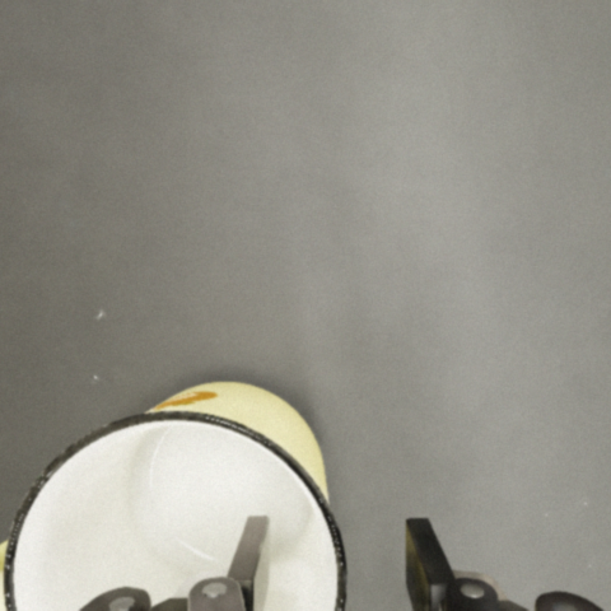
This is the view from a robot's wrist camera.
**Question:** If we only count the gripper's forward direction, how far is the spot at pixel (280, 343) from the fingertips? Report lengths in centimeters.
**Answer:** The spot at pixel (280, 343) is 7cm ahead.

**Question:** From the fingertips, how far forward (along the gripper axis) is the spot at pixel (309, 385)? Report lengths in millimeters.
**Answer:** Close to 72mm.

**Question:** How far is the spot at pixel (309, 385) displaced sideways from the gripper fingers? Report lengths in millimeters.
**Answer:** Maybe 11mm to the left.

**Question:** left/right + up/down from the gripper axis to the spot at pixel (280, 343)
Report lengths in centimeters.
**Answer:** Go 2cm to the left and 6cm up.

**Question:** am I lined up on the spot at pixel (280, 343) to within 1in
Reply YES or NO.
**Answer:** NO

